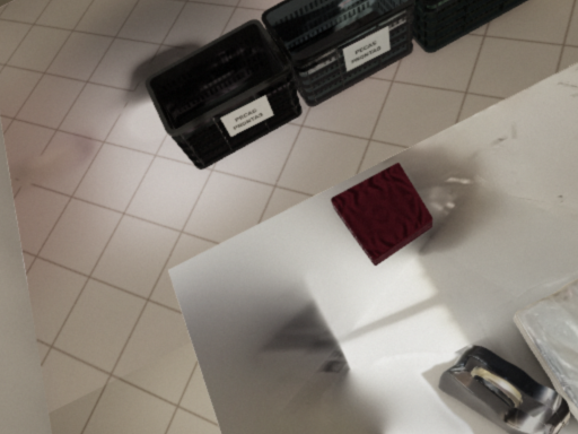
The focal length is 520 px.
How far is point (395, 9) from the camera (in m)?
2.028
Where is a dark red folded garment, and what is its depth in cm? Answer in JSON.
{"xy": [377, 228], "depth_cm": 106.5}
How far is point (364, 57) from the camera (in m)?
2.145
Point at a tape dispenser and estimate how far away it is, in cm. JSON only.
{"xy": [523, 421], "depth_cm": 85.0}
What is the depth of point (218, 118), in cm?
208.2
